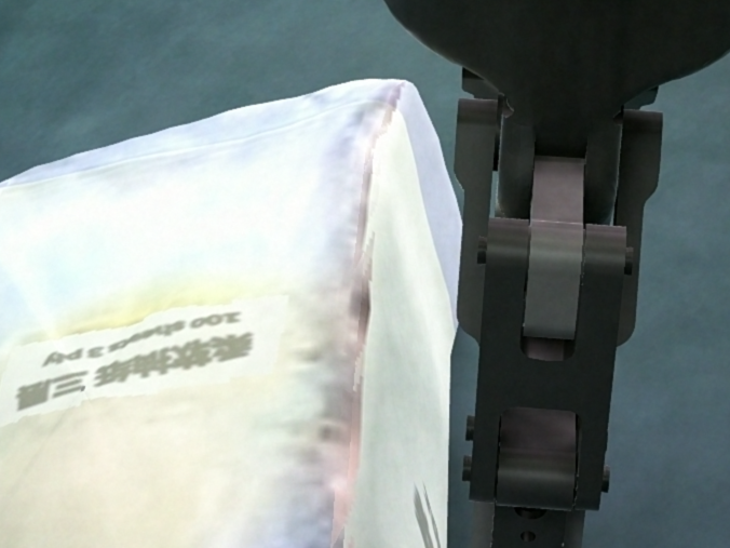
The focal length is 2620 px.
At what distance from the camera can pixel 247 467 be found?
1.729ft

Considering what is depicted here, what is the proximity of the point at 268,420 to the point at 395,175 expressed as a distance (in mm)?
96

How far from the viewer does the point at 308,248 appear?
578mm

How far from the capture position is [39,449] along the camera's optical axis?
1.821ft

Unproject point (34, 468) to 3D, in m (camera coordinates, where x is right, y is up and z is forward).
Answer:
(-0.069, -0.041, 0.550)

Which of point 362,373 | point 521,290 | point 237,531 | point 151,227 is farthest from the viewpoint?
point 151,227

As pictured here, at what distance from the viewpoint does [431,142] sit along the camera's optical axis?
63.8 cm

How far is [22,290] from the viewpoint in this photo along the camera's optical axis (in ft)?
1.987

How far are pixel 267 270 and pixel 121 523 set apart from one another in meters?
0.075

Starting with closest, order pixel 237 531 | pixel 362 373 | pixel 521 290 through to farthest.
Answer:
pixel 521 290
pixel 237 531
pixel 362 373

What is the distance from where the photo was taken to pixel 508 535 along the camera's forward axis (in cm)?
51.3

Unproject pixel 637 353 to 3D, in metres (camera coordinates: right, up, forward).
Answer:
(0.064, -0.019, 0.618)

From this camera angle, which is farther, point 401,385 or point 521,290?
point 401,385

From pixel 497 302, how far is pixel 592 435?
33 mm

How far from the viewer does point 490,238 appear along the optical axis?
454 millimetres

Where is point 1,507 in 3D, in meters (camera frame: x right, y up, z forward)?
(-0.076, -0.049, 0.545)

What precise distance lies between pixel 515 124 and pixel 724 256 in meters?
0.172

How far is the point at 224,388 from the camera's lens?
548 millimetres

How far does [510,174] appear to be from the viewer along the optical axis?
0.477m

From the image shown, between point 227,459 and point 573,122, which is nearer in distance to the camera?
point 573,122

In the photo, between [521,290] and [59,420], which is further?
[59,420]

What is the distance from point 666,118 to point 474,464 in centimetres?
22.7

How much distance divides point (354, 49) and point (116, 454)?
24.3cm
